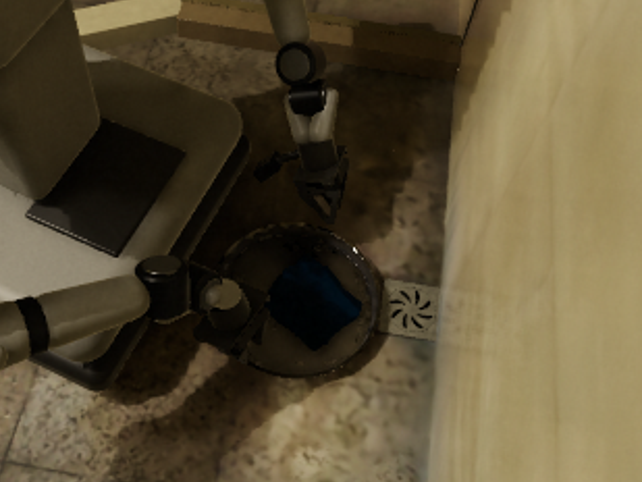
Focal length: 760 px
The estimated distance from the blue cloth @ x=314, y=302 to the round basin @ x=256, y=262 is 0.12 m.
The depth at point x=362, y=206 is 1.33 m.
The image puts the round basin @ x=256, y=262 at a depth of 1.25 m.
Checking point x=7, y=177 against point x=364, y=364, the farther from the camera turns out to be point x=364, y=364.
